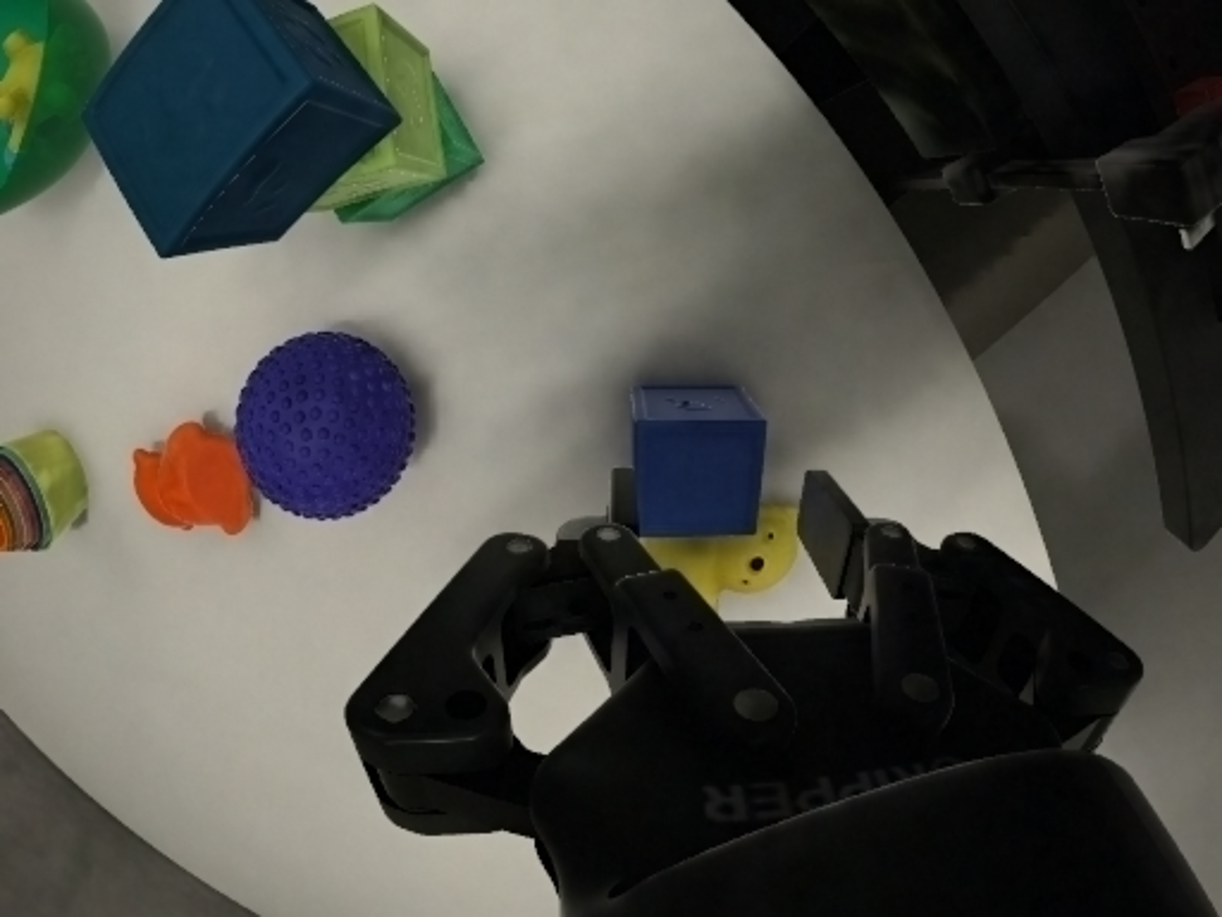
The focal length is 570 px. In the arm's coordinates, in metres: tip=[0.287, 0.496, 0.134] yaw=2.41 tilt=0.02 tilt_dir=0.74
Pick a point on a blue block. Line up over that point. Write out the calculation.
Blue block: pixel (683, 485)
Where the gripper would land: (692, 424)
Gap right in the image: about -0.002 m
Gap up in the image: about -0.027 m
Image right, in the arm's axes = (cos(yaw), sin(yaw)) = (cos(2.41), sin(2.41)) = (-0.744, 0.668)
Image up, in the arm's axes = (-sin(yaw), cos(yaw)) = (-0.668, -0.744)
Move = gap right * image right + gap up * image up = -0.002 * (-0.744, 0.668) + (-0.027) * (-0.668, -0.744) = (0.020, 0.019) m
New position = tip + move = (0.287, 0.496) + (0.020, 0.019) = (0.307, 0.515) m
Length of the move = sqrt(0.020^2 + 0.019^2) = 0.028 m
Lined up already (within 0.02 m)? 0.028 >= 0.02, so no
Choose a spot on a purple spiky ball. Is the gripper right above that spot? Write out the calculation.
Purple spiky ball: pixel (297, 411)
Where the gripper would land: (692, 424)
Gap right in the image: about -0.153 m
Gap up in the image: about 0.012 m
Image right, in the arm's axes = (cos(yaw), sin(yaw)) = (cos(2.41), sin(2.41)) = (-0.744, 0.668)
Image up, in the arm's axes = (-sin(yaw), cos(yaw)) = (-0.668, -0.744)
Move = gap right * image right + gap up * image up = -0.153 * (-0.744, 0.668) + 0.012 * (-0.668, -0.744) = (0.106, -0.111) m
New position = tip + move = (0.287, 0.496) + (0.106, -0.111) = (0.393, 0.385) m
Length of the move = sqrt(0.106^2 + (-0.111)^2) = 0.153 m
Lined up (within 0.02 m)? 0.153 >= 0.02, so no
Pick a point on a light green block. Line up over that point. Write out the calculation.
Light green block: pixel (423, 158)
Where the gripper would land: (692, 424)
Gap right in the image: about -0.097 m
Gap up in the image: about 0.100 m
Image right, in the arm's axes = (cos(yaw), sin(yaw)) = (cos(2.41), sin(2.41)) = (-0.744, 0.668)
Image up, in the arm's axes = (-sin(yaw), cos(yaw)) = (-0.668, -0.744)
Move = gap right * image right + gap up * image up = -0.097 * (-0.744, 0.668) + 0.100 * (-0.668, -0.744) = (0.005, -0.139) m
New position = tip + move = (0.287, 0.496) + (0.005, -0.139) = (0.292, 0.357) m
Length of the move = sqrt(0.005^2 + (-0.139)^2) = 0.139 m
Lined up already (within 0.02 m)? 0.139 >= 0.02, so no
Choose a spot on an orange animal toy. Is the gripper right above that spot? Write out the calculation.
Orange animal toy: pixel (194, 469)
Where the gripper would land: (692, 424)
Gap right in the image: about -0.258 m
Gap up in the image: about -0.034 m
Image right, in the arm's axes = (cos(yaw), sin(yaw)) = (cos(2.41), sin(2.41)) = (-0.744, 0.668)
Image up, in the arm's axes = (-sin(yaw), cos(yaw)) = (-0.668, -0.744)
Move = gap right * image right + gap up * image up = -0.258 * (-0.744, 0.668) + (-0.034) * (-0.668, -0.744) = (0.215, -0.147) m
New position = tip + move = (0.287, 0.496) + (0.215, -0.147) = (0.502, 0.349) m
Length of the move = sqrt(0.215^2 + (-0.147)^2) = 0.260 m
Lined up (within 0.02 m)? 0.260 >= 0.02, so no
